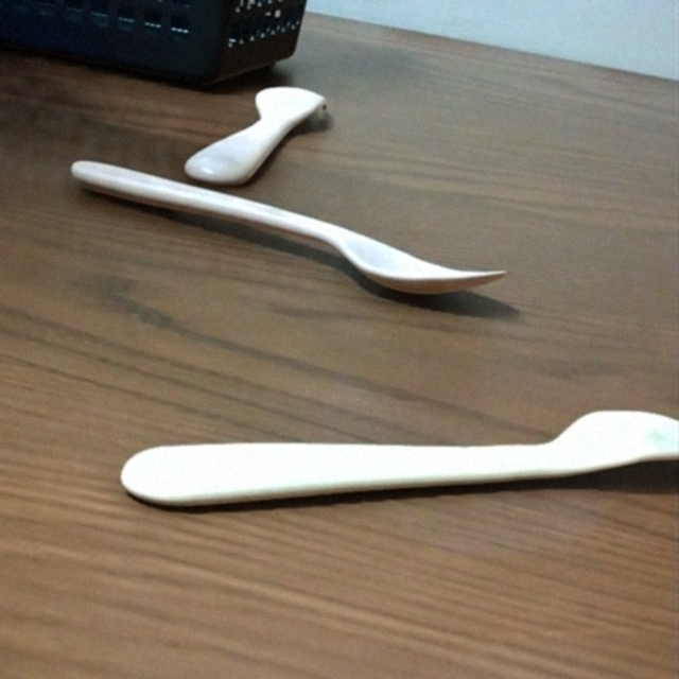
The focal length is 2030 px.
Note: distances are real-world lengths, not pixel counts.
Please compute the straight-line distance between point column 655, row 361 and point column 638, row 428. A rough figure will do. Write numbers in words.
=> Four inches
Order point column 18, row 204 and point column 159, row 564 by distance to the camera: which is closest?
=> Point column 159, row 564
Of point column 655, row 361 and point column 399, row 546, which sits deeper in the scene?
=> Point column 655, row 361
